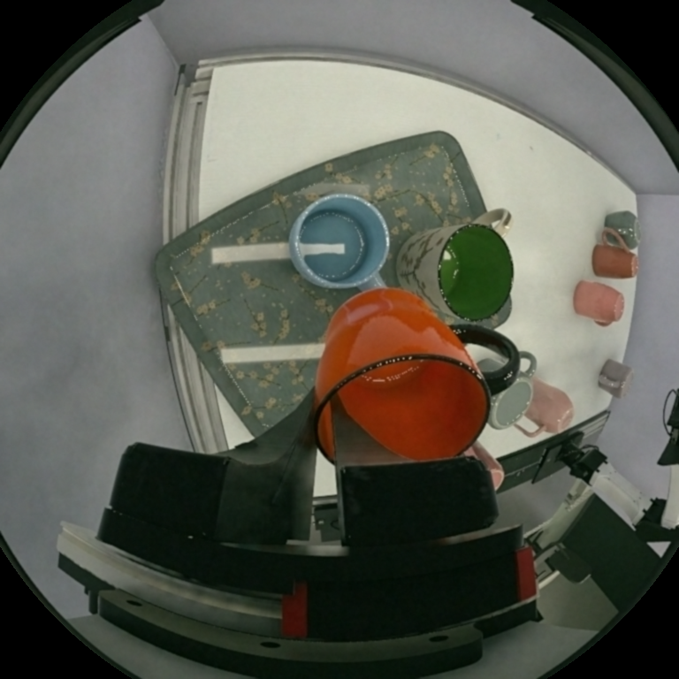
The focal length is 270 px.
The dusty pink mug at pixel <553, 418> or the greyish-mauve mug at pixel <608, 378>: which one is farther away from the camera?
The greyish-mauve mug
How far is the terracotta mug at pixel <615, 267> from me, looking through this camera?
35.3 centimetres
Calculate the distance from the point at <462, 260> to the terracotta mug at pixel <615, 267>.
41.8 centimetres
In three-dimensional space, how far apart are the greyish-mauve mug at pixel <608, 378> and the point at <446, 440>?
76.5 centimetres
i need the depth for the cream mug at pixel <461, 283>
34.4 centimetres
Depth of the dark grey-green mug at pixel <630, 235> from the viewer?
32.8 centimetres
